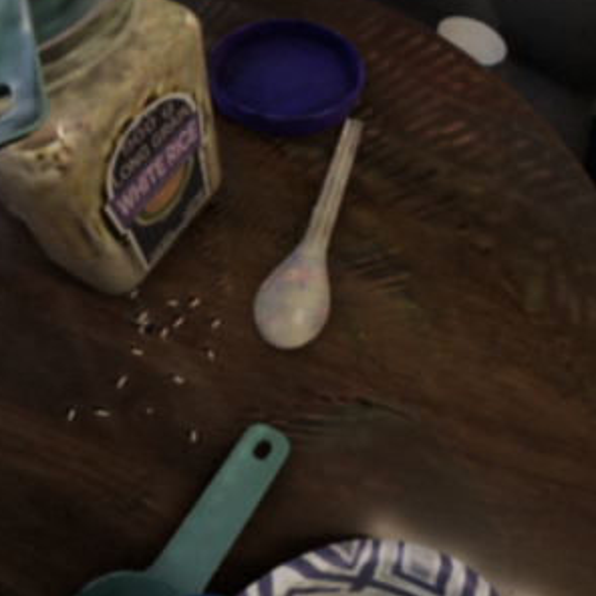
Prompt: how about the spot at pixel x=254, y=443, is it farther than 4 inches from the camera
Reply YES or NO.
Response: YES.

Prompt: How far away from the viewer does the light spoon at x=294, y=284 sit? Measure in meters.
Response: 0.275 meters.

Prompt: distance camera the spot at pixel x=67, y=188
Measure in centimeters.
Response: 18.6 centimeters.

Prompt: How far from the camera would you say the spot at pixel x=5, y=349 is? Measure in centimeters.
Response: 26.4 centimeters.

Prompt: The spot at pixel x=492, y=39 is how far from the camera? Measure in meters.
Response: 1.260 meters.

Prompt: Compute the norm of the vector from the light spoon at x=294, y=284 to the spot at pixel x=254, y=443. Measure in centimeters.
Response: 8.1 centimeters.

